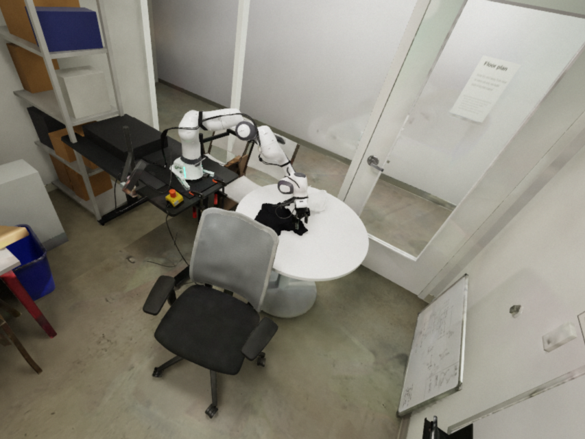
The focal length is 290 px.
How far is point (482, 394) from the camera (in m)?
1.199
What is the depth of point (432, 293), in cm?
241.1
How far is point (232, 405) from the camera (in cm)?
168.0
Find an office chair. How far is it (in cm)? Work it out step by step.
Pixel: (242, 250)
Opposite edges: (186, 359), (273, 229)
Size in pixels = √((273 − 186)² + (359 − 229)²) = 156 px
Actual size ≈ 81.1 cm
Distance from the camera = focal length × actual size ÷ size in pixels = 290 × 81.1 ÷ 156 = 150.8 cm
